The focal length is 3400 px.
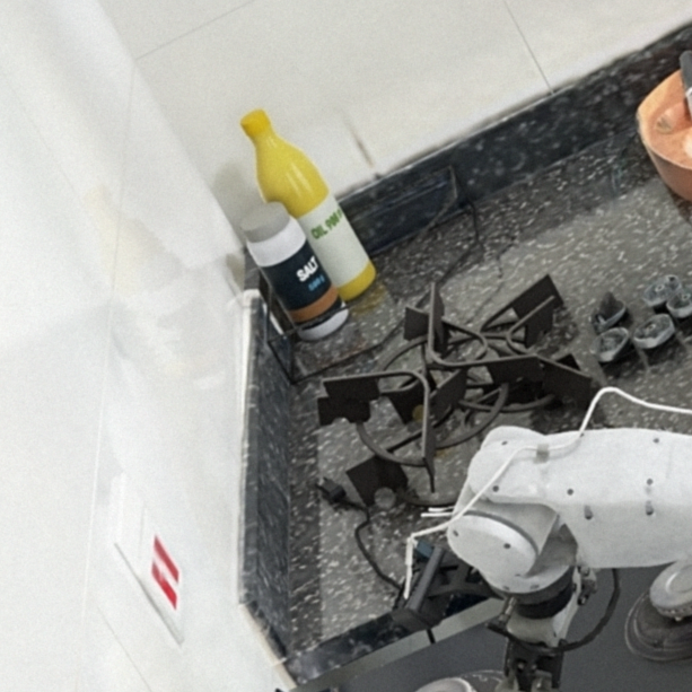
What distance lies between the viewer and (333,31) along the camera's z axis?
3.787m

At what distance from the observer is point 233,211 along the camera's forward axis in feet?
12.724

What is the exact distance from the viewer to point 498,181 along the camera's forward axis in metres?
3.860

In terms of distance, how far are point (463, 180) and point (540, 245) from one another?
0.614 feet

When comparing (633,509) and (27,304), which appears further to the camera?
(27,304)

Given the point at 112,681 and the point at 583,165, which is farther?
the point at 583,165

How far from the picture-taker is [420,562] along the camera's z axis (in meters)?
2.837

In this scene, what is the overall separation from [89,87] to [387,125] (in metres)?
0.430

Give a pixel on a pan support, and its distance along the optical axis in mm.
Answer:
(502, 377), 3337 mm

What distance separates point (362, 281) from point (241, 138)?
0.214 metres

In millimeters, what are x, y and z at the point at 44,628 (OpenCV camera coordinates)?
(-237, 222, 2670)

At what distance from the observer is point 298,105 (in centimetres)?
382.4

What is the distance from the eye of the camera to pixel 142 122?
370.2 cm

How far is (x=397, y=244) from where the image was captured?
12.705 feet

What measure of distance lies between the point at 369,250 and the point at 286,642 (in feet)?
2.486

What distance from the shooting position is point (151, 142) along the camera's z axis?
370.1 cm

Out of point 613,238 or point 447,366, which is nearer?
point 447,366

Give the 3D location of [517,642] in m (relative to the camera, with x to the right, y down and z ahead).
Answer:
(0.138, 0.238, 2.732)

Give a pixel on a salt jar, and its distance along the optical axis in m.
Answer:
(311,283), 3.746 m
